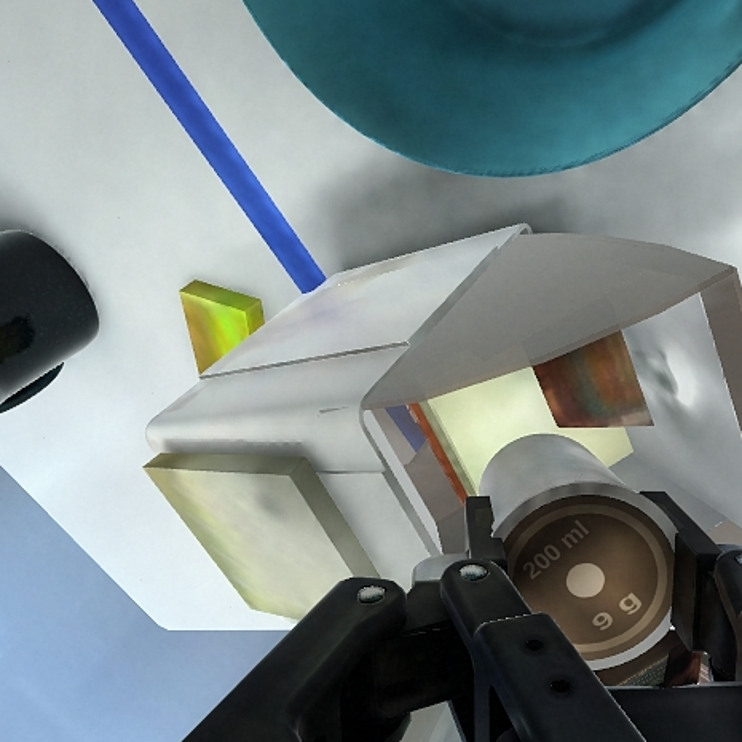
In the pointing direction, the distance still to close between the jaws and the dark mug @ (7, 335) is 26.5 cm.
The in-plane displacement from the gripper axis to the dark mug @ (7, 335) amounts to 30.4 cm left and 1.4 cm up.
